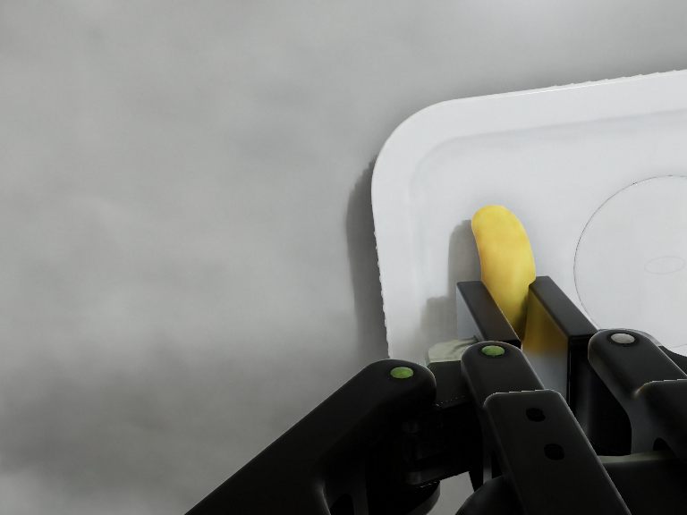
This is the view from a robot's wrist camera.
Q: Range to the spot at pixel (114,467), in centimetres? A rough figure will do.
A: The depth is 24 centimetres.
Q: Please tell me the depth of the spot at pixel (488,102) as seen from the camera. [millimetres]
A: About 178 millimetres.
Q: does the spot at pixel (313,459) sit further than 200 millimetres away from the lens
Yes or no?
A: No.
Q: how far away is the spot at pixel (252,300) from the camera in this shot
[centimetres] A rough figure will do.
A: Depth: 23 centimetres.
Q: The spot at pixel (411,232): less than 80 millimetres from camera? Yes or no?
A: No.
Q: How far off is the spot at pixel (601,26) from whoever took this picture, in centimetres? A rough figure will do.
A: Maybe 20 centimetres.
